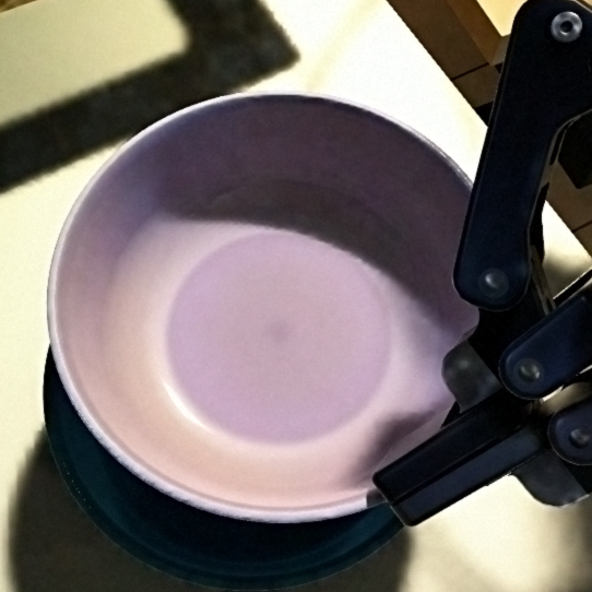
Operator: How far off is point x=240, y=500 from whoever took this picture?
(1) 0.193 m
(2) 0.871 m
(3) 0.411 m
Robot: 1
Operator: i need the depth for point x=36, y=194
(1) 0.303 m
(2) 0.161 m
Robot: 1
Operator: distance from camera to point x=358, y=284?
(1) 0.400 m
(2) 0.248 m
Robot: 2
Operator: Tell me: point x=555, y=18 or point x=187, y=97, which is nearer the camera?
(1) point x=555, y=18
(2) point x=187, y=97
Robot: 1
